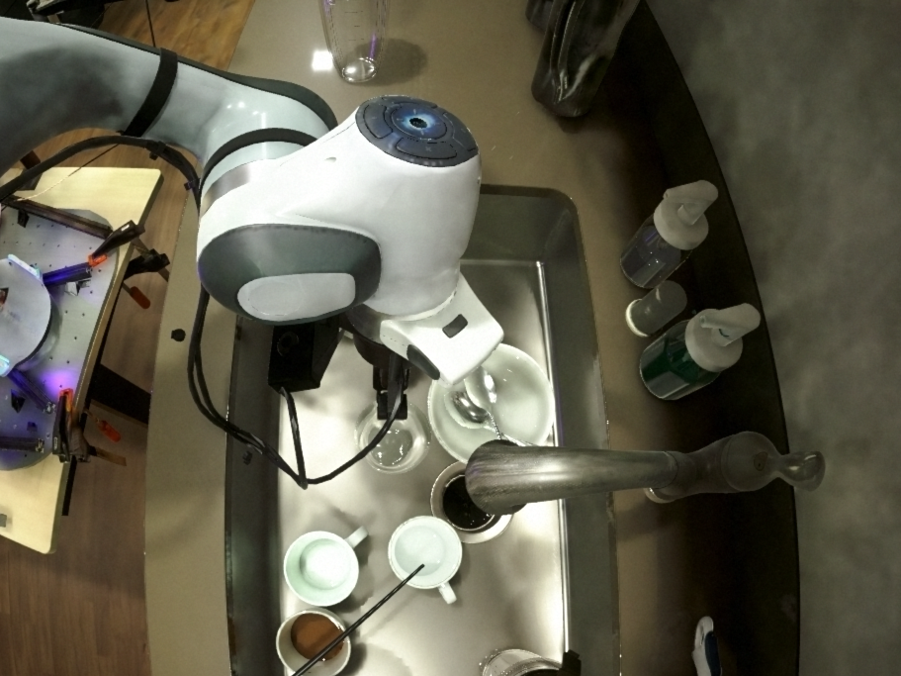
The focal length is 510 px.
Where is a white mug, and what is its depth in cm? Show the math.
Location: (437, 556)
Opposite edges: (391, 536), (458, 568)
Size in the image = √((458 − 391)² + (568 − 536)²) = 74 px
Physical size ≈ 8.9 cm
Depth = focal length × physical size ÷ size in the image = 510 × 8.9 ÷ 74 = 61.3 cm
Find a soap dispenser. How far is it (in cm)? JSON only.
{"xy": [645, 247], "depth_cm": 50.6}
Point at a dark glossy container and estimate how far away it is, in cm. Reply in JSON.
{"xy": [573, 92], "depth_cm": 58.7}
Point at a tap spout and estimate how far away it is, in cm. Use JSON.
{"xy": [497, 461], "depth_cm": 32.6}
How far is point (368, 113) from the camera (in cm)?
24.3
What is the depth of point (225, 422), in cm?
45.4
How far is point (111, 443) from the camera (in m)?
1.298
